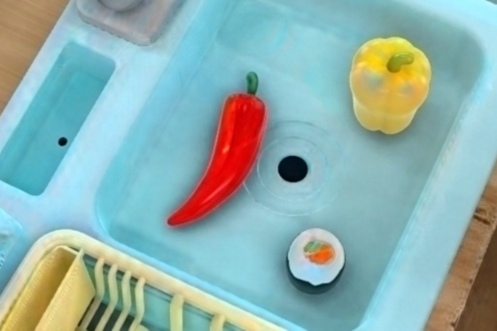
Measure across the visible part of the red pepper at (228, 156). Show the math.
Physical size ≈ 2.5 cm
Opposite edges: (213, 149), (252, 168)
Apparent size = √((252 − 213)² + (168 − 149)²) = 43 px
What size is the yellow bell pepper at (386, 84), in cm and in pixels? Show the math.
Physical size ≈ 4.5 cm
Opposite edges: (349, 77), (427, 92)
Apparent size = √((427 − 349)² + (92 − 77)²) = 79 px
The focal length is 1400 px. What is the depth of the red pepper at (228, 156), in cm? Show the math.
Distance = focal length × physical size ÷ apparent size = 1400 × 2.5 ÷ 43 = 81.4 cm
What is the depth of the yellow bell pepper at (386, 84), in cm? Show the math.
Distance = focal length × physical size ÷ apparent size = 1400 × 4.5 ÷ 79 = 79.7 cm
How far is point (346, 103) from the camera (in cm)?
85.5
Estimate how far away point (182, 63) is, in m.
0.826
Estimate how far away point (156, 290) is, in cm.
74.3
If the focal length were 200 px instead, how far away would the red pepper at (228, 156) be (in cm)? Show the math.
Distance = focal length × physical size ÷ apparent size = 200 × 2.5 ÷ 43 = 11.6 cm
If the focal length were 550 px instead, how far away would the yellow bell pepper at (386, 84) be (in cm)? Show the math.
Distance = focal length × physical size ÷ apparent size = 550 × 4.5 ÷ 79 = 31.3 cm
